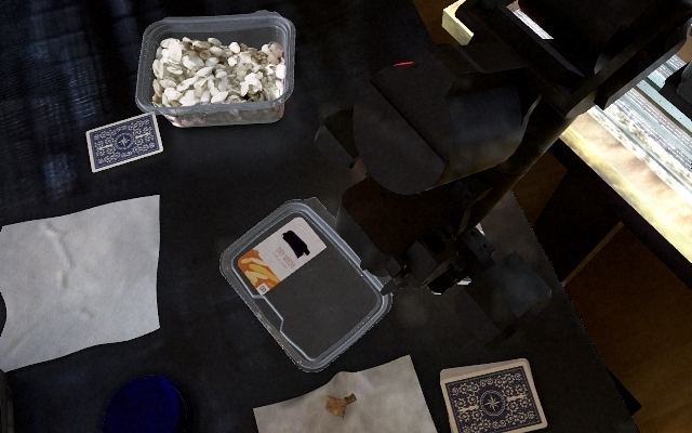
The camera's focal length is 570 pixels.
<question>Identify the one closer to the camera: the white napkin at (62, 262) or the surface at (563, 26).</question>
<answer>It looks like the surface at (563, 26) is nearer.</answer>
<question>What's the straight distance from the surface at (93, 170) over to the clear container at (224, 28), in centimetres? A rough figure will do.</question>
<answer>I'd say 23 centimeters.</answer>
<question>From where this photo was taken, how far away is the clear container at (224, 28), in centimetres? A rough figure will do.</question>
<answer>I'd say 70 centimeters.</answer>
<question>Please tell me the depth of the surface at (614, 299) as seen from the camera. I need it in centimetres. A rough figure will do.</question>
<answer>Close to 134 centimeters.</answer>
